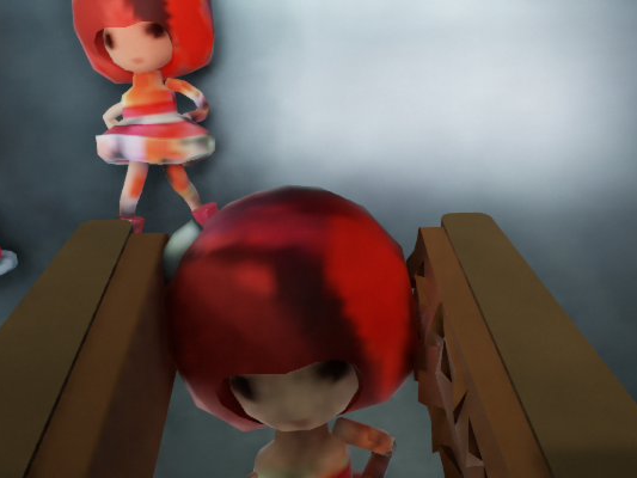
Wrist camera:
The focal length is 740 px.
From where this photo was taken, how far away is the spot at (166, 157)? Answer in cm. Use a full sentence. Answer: The spot at (166, 157) sits 11 centimeters from the camera.
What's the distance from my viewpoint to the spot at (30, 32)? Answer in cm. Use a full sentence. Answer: The camera sees the spot at (30, 32) at a depth of 12 centimeters.
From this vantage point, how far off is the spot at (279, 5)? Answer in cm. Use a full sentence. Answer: Seen from the camera, the spot at (279, 5) lies at a depth of 12 centimeters.
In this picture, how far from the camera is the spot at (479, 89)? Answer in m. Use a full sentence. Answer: Measured from the camera, the spot at (479, 89) is 0.12 meters away.
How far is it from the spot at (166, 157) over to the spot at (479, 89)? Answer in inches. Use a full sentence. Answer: The distance from the spot at (166, 157) to the spot at (479, 89) is 2 inches.
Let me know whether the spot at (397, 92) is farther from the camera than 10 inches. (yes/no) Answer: No
